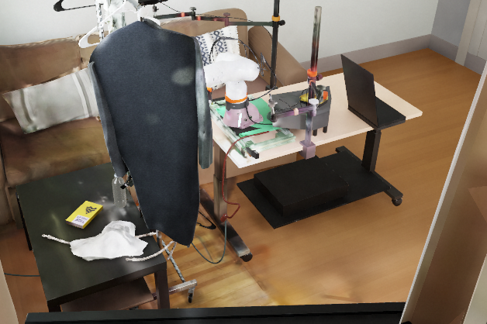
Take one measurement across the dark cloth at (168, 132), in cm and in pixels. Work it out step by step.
True span ≈ 46.5 cm
Edge pixels: (106, 147), (211, 122)
Span in pixels = √((211 - 106)² + (147 - 122)²) = 108 px
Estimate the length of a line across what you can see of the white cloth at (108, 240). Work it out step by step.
True span ≈ 30.6 cm
Edge pixels: (70, 245), (134, 237)
Span in pixels = √((134 - 70)² + (245 - 237)²) = 64 px
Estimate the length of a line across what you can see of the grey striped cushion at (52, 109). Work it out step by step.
True span ≈ 28.0 cm
Edge pixels: (44, 83), (57, 124)
Span in pixels = √((57 - 44)² + (124 - 83)²) = 43 px
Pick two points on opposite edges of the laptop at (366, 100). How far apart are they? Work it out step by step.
True span ≈ 41.0 cm
Edge pixels: (342, 69), (388, 127)
Span in pixels = √((388 - 342)² + (127 - 69)²) = 74 px
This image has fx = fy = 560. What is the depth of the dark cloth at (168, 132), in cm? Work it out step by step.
Depth = focal length × true span / span in pixels = 560 × 46.5 / 108 = 241.1 cm
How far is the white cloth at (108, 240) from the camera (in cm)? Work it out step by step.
Depth = focal length × true span / span in pixels = 560 × 30.6 / 64 = 267.8 cm
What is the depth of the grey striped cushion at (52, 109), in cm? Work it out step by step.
Depth = focal length × true span / span in pixels = 560 × 28.0 / 43 = 364.7 cm
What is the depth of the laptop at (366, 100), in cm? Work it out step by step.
Depth = focal length × true span / span in pixels = 560 × 41.0 / 74 = 310.3 cm
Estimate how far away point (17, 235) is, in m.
3.450
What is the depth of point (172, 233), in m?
2.660
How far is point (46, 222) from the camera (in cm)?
287.9
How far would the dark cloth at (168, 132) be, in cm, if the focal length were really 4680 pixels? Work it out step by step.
Depth = focal length × true span / span in pixels = 4680 × 46.5 / 108 = 2015.0 cm
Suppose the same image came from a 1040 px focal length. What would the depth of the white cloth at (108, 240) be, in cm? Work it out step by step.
Depth = focal length × true span / span in pixels = 1040 × 30.6 / 64 = 497.2 cm
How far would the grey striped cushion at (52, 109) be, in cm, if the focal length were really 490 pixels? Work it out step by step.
Depth = focal length × true span / span in pixels = 490 × 28.0 / 43 = 319.1 cm
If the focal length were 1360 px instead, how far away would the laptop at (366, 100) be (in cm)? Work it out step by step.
Depth = focal length × true span / span in pixels = 1360 × 41.0 / 74 = 753.5 cm
